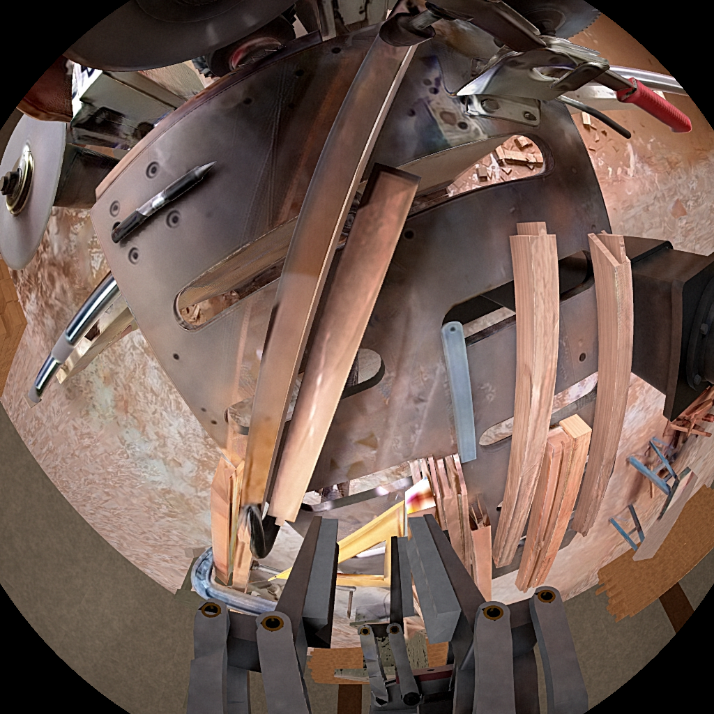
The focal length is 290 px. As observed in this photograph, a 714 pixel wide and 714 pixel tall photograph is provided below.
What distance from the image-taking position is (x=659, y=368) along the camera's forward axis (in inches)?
8.05

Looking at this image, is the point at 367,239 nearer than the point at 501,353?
Yes

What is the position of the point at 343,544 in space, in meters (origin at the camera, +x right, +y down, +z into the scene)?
(-0.011, 0.152, 0.202)

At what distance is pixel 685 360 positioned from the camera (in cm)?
16.0

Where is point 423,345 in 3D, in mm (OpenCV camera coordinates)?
(61, -11, 262)

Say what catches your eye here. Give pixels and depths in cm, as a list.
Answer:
- blue-grey ruler [464,421]: 29.0 cm
- light brown wooden strip [374,223]: 19.7 cm
- long wooden strip [606,433]: 26.6 cm
- chrome rod [94,300]: 32.1 cm
- grooved wooden strip [556,454]: 27.0 cm

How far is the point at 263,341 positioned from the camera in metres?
0.26

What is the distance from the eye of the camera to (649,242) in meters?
0.23

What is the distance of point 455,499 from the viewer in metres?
0.29

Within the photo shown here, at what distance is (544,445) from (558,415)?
2.59 inches

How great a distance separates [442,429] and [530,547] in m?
0.34

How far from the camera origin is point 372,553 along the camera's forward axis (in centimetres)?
40.7

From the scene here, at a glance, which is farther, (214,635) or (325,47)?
(325,47)

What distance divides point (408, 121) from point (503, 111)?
92 mm

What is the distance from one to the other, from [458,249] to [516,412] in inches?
7.18

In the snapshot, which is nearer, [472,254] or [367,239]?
[367,239]

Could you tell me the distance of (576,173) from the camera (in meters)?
0.19

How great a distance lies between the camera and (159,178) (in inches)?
7.93
